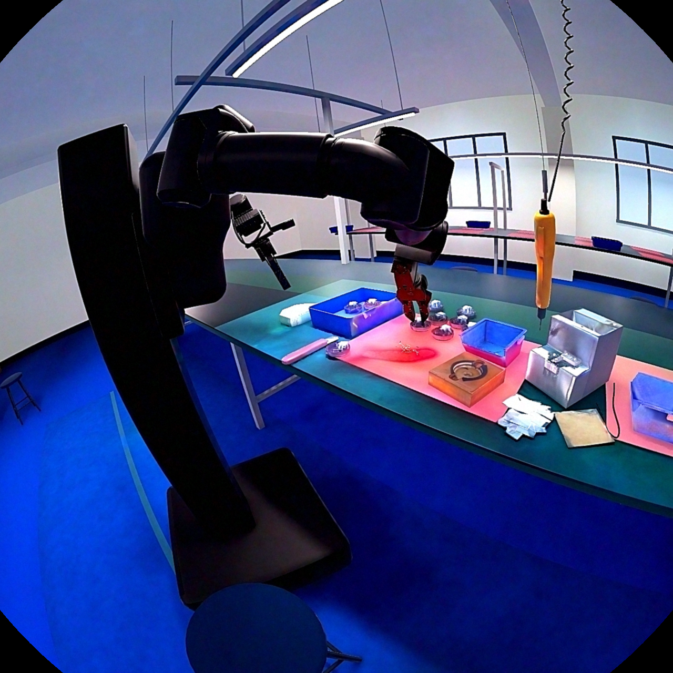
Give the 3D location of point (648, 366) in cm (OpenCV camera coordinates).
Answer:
(81.5, 7.9, 47.3)

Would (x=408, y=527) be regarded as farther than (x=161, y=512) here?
No

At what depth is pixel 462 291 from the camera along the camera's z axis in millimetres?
1172

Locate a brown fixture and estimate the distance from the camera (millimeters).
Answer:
[468,383], 528 millimeters

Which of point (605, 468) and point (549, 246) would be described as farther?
point (549, 246)

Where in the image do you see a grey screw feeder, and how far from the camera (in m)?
[574, 338], 0.455 m

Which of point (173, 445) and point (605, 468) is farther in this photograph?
point (173, 445)

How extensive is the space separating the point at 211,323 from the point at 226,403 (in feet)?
3.42

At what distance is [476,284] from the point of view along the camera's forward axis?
1239 mm

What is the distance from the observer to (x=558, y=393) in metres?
0.46

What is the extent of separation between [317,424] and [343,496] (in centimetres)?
55.9

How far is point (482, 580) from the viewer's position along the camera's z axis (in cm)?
73.6

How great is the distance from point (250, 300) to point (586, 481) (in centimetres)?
142.7

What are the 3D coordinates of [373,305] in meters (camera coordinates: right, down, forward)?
(0.133, -0.112, 1.061)

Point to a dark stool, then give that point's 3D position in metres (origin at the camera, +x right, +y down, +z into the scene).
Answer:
(232,641), at (-0.221, 0.644, 0.366)

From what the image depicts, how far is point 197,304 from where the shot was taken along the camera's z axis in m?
0.57

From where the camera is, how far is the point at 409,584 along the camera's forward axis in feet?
2.60

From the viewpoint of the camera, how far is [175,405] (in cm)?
61.0

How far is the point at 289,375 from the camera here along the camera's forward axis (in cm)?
229.9

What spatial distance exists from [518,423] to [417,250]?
0.42m
